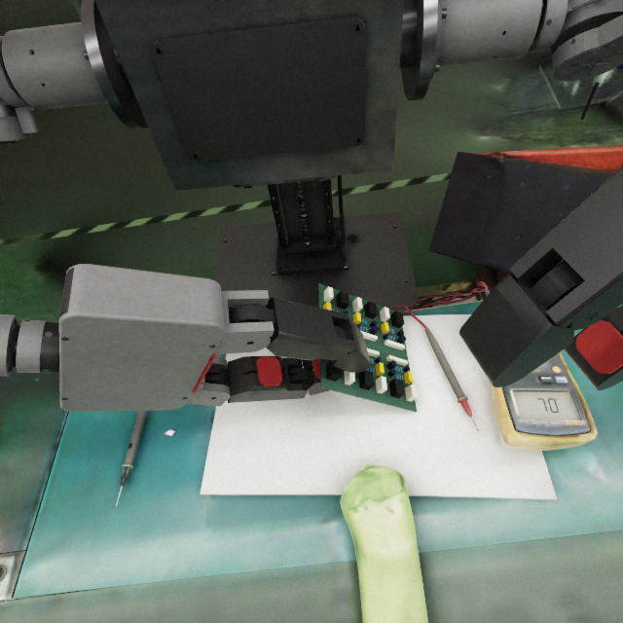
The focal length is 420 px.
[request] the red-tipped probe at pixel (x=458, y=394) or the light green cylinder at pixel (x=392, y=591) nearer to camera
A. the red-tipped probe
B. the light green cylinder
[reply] B
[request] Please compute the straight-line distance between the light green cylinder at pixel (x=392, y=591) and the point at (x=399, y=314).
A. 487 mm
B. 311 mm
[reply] B
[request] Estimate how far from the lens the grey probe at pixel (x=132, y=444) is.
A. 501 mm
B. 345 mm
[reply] A
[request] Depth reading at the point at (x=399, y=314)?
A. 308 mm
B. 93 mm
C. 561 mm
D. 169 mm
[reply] C
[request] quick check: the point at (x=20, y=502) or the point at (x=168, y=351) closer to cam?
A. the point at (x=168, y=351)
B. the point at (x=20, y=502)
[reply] A
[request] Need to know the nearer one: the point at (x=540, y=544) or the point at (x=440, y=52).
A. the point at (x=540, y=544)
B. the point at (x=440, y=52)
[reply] A
